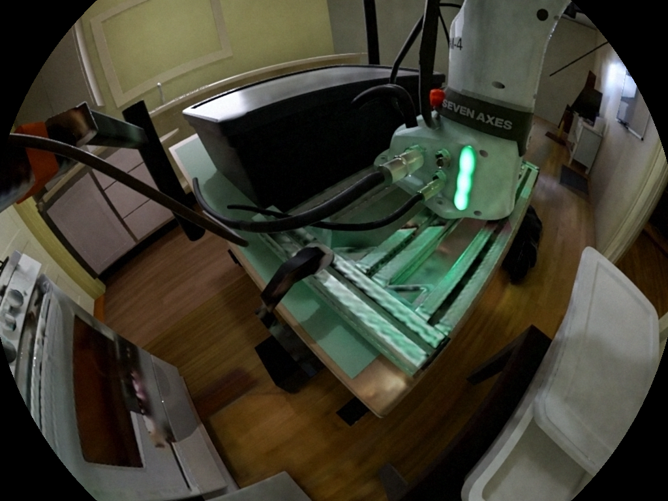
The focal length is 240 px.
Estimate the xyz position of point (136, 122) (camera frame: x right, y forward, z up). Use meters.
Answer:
(-0.250, 0.195, 0.161)

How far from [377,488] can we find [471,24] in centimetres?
112.9

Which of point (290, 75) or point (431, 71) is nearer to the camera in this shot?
point (431, 71)

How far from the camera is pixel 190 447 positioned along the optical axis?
532 mm

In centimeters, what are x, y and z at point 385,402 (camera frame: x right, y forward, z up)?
(4.6, 18.0, -13.7)

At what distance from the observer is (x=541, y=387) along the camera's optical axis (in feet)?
0.824

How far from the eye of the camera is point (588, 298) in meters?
0.319

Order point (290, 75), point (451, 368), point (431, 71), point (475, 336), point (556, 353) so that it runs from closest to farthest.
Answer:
1. point (431, 71)
2. point (556, 353)
3. point (290, 75)
4. point (451, 368)
5. point (475, 336)

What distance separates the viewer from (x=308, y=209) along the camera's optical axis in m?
0.311

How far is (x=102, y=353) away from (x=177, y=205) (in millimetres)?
818

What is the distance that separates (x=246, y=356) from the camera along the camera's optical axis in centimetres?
94.5

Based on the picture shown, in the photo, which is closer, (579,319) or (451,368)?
(579,319)

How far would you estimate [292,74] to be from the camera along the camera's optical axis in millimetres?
532

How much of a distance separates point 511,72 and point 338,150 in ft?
0.898

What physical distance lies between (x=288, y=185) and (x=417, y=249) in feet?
0.664

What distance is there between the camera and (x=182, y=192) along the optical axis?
30.1cm

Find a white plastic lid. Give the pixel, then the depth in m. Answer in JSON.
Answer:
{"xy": [569, 370], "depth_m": 0.239}

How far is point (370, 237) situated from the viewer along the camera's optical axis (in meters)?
0.315
